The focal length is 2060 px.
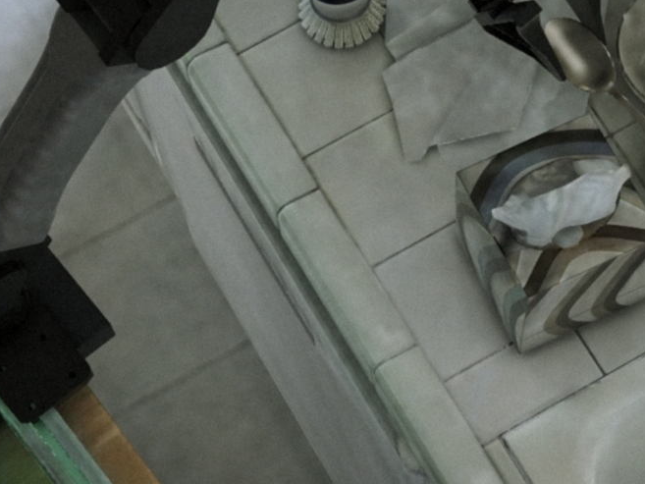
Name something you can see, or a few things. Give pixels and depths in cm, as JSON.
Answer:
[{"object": "striped tissue box", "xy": [598, 269], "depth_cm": 150.5}, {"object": "metal spoon", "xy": [594, 77], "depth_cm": 160.7}]

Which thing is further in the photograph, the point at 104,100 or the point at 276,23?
the point at 276,23

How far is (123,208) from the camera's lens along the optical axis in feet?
8.78

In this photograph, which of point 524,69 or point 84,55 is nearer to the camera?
point 84,55

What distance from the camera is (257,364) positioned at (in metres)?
2.59

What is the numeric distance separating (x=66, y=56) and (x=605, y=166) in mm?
403

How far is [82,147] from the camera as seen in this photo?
145.9cm

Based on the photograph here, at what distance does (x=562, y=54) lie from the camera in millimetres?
1606

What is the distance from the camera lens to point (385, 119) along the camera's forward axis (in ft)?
5.56

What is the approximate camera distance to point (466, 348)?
1.62 m

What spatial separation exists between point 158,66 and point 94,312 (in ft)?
1.02

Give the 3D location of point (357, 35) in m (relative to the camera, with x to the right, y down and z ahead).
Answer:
(0.029, -0.171, 1.711)

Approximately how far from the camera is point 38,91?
4.654ft

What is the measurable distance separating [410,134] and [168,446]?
0.98 metres

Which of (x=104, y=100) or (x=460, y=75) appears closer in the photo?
(x=104, y=100)

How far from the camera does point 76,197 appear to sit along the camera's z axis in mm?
2687

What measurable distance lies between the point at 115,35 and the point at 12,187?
16.2cm

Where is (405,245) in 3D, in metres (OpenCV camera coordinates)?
(0.067, 0.003, 1.652)
